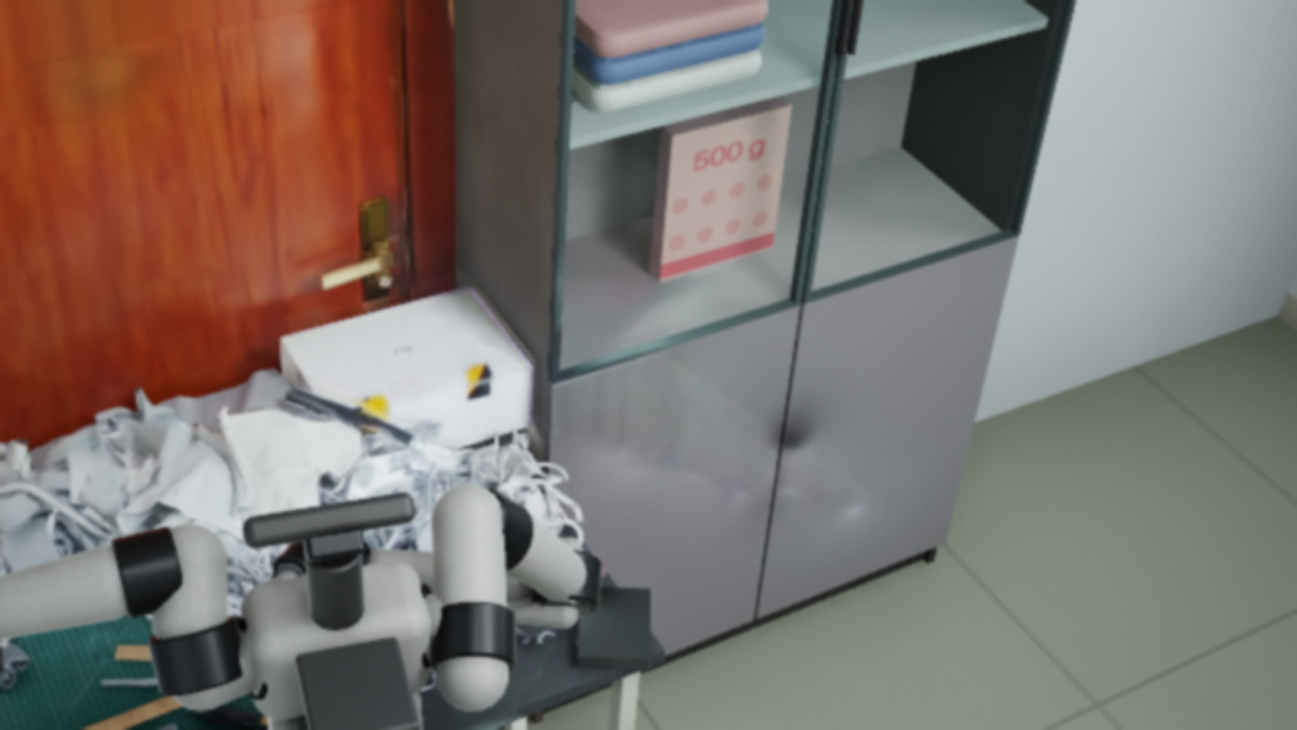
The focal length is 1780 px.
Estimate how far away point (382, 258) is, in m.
2.871
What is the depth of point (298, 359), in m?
2.811
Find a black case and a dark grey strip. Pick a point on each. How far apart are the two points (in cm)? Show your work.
Black case: pixel (606, 645), depth: about 252.2 cm
Dark grey strip: pixel (313, 402), depth: about 270.8 cm
Offset in the image plane: about 56.5 cm
Depth offset = 270.8 - 252.2 = 18.6 cm
Total distance = sqrt(offset in the image plane^2 + depth offset^2) = sqrt(56.5^2 + 18.6^2) = 59.5 cm
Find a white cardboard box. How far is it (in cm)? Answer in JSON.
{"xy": [424, 359], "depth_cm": 283.5}
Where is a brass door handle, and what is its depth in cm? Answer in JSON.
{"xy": [373, 211], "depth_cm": 286.2}
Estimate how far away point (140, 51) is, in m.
2.498
